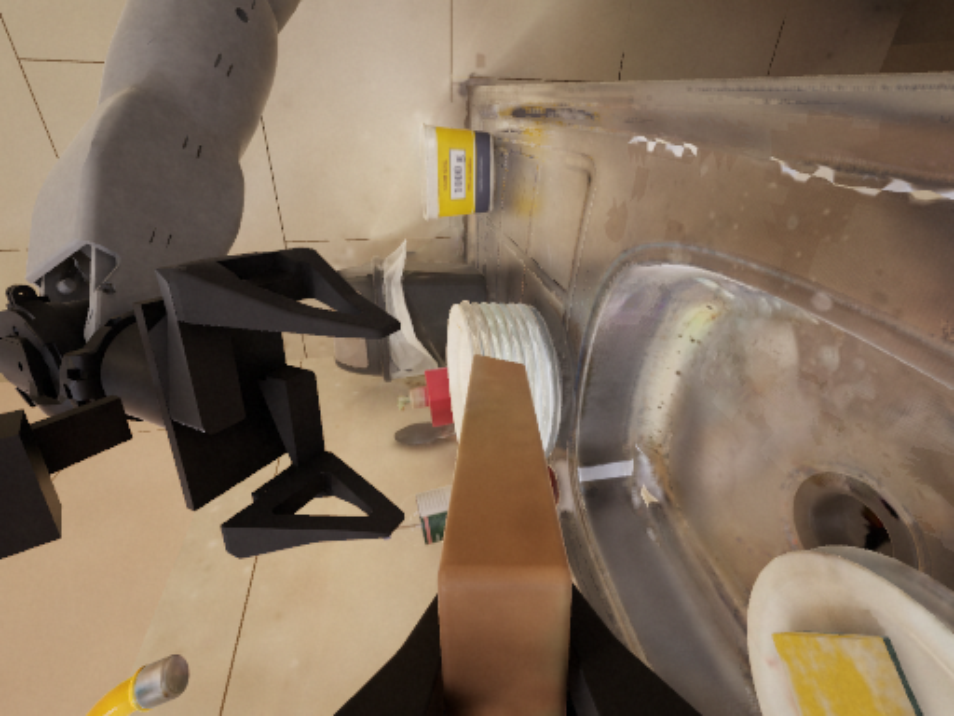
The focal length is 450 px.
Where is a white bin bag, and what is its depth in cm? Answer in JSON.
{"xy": [410, 351], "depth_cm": 85.7}
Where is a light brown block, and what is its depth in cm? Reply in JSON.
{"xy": [489, 517], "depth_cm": 7.1}
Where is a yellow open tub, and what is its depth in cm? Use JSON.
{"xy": [448, 176], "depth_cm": 73.0}
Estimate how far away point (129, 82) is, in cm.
29.5
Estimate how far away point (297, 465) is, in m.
0.245
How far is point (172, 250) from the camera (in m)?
0.280
